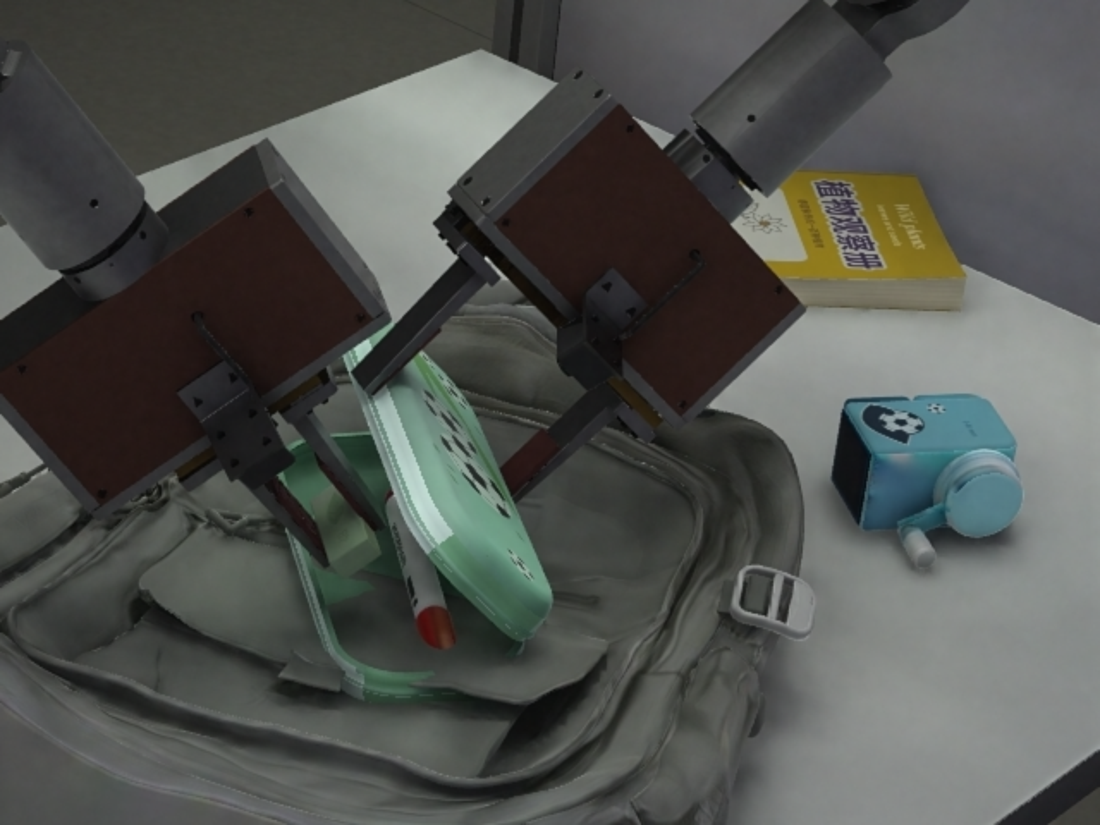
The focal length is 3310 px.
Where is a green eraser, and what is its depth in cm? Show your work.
Position in the image: (348, 535)
Edge pixels: (323, 543), (360, 517)
Apparent size = √((360 − 323)² + (543 − 517)²) = 45 px
Real size ≈ 2.0 cm
Depth = focal length × real size ÷ apparent size = 3310 × 2.0 ÷ 45 = 147.1 cm
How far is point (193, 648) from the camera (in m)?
1.436
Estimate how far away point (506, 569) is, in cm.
140.0
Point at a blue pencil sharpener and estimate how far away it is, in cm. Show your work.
Position in the image: (920, 476)
Edge pixels: (835, 485), (1020, 477)
Apparent size = √((1020 − 835)² + (485 − 477)²) = 185 px
Real size ≈ 9.5 cm
Depth = focal length × real size ÷ apparent size = 3310 × 9.5 ÷ 185 = 170.0 cm
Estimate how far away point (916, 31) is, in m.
1.483
